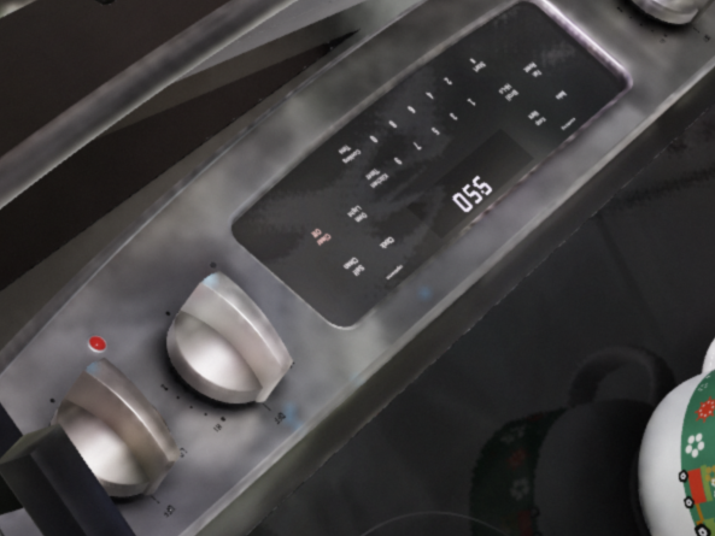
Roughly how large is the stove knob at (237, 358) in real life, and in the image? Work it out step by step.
True size ≈ 5.3 cm
Endpoints: (183, 304), (271, 392)
Apparent size = √((271 - 183)² + (392 - 304)²) = 124 px
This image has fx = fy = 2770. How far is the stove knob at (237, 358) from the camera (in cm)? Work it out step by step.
Depth = focal length · true size / apparent size = 2770 · 5.3 / 124 = 118.4 cm
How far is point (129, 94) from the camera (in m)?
1.391
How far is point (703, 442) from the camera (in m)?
1.307
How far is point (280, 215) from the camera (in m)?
1.283
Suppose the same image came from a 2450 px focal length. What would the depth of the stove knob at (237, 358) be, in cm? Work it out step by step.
Depth = focal length · true size / apparent size = 2450 · 5.3 / 124 = 104.7 cm
